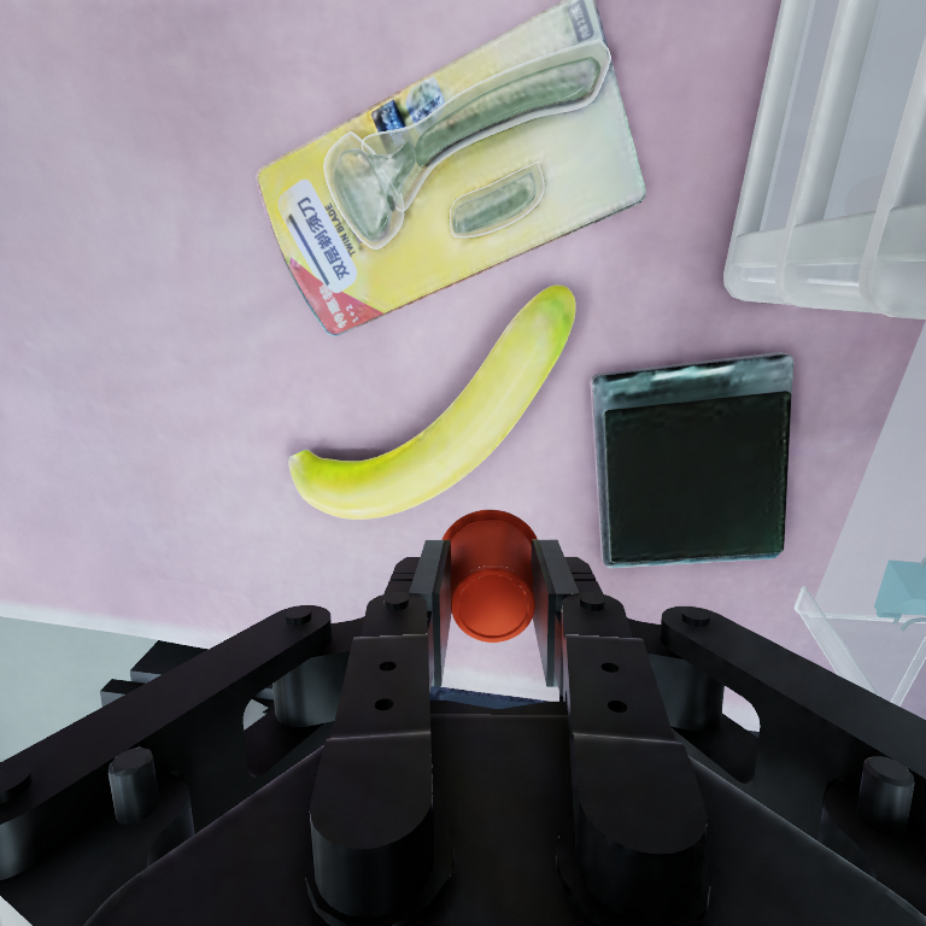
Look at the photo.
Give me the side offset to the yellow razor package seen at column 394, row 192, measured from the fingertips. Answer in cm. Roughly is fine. Left by 5 centimeters.
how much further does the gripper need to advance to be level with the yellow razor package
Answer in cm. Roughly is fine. 17 centimeters.
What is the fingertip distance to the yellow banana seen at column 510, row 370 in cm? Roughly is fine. 17 centimeters.
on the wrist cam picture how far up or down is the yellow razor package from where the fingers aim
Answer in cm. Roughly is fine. Up by 14 centimeters.
